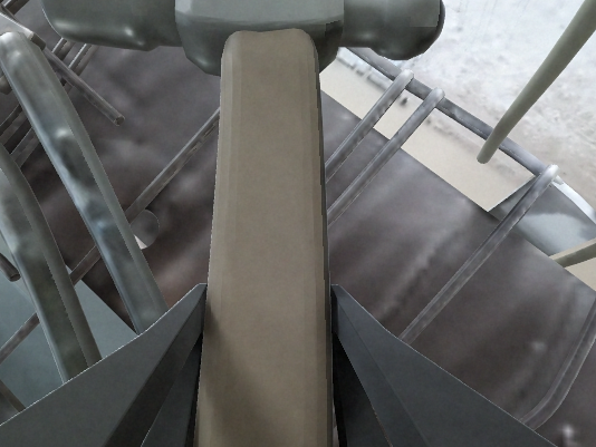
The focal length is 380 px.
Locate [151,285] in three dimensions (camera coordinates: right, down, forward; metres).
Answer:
(-0.059, 0.025, 0.153)

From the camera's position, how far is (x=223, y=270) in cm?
10.3

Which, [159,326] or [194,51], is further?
[194,51]

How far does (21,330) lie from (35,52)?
0.416 feet

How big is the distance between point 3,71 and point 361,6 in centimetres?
15.8

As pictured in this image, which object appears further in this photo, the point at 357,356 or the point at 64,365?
the point at 64,365

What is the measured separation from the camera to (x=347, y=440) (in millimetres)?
93

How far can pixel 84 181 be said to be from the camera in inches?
6.22

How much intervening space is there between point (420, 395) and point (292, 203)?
0.201ft

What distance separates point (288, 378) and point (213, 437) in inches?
0.88

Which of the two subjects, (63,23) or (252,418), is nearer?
(252,418)

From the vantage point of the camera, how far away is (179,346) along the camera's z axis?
3.14 inches

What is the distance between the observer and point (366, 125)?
0.173 meters

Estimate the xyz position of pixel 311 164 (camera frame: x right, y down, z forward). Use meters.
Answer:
(0.004, -0.017, 0.112)

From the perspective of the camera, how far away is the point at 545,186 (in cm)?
15.8

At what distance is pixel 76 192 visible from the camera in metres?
0.158

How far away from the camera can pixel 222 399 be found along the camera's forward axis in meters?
0.092
